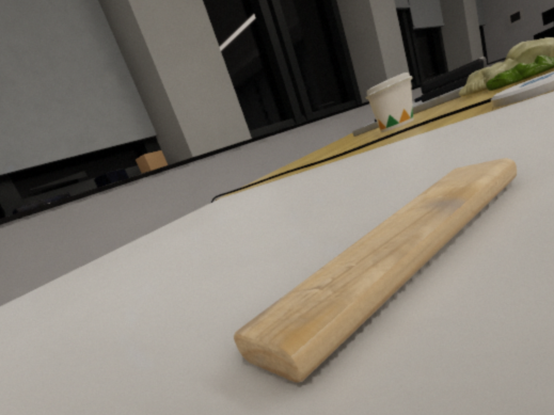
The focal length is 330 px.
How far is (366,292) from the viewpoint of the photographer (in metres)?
0.087

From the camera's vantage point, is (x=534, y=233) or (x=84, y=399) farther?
(x=534, y=233)

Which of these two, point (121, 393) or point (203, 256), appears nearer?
point (121, 393)

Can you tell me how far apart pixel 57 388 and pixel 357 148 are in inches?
20.66

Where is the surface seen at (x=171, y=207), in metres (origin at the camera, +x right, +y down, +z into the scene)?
(-0.529, 0.011, 1.539)

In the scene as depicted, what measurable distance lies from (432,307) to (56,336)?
0.198m

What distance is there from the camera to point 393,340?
78 millimetres

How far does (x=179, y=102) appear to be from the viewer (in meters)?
1.704

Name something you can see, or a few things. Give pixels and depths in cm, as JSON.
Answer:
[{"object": "short wooden crossbar", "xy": [317, 306], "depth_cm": 8.3}, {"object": "paper cup", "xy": [397, 112], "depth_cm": 68.9}, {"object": "round white disc", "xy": [507, 98], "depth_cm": 41.4}]

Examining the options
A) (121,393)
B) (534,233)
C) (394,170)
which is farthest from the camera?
(394,170)

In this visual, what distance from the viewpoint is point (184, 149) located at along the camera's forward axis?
68.08 inches

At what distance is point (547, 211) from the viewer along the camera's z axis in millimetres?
123

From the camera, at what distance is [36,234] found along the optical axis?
1099 millimetres

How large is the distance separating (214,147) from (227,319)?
5.789 ft

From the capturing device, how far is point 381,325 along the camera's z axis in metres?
0.086

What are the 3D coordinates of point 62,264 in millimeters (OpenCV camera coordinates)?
(-855, 220, 1139)

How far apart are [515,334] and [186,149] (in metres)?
1.760

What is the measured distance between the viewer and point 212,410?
70mm
